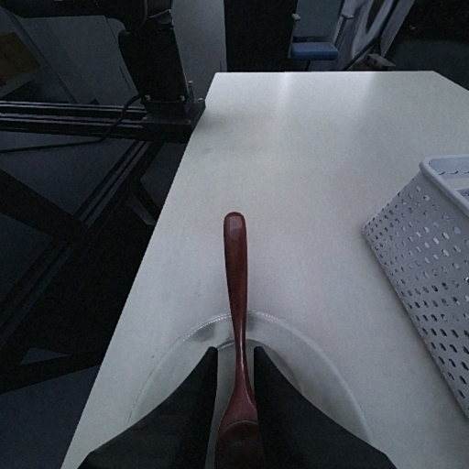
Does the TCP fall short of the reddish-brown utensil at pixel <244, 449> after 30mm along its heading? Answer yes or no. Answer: no
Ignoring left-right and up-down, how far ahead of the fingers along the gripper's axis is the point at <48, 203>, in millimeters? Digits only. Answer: 90
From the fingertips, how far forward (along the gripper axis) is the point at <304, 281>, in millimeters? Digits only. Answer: 72
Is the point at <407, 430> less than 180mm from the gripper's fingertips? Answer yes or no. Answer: yes
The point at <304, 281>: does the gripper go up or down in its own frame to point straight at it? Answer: up
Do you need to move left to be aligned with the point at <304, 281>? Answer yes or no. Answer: no
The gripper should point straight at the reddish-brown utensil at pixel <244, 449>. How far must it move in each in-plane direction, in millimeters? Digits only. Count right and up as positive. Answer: 6, -63
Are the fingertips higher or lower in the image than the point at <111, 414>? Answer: higher
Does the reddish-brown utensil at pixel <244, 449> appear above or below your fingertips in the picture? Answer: below
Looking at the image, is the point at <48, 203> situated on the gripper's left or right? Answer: left
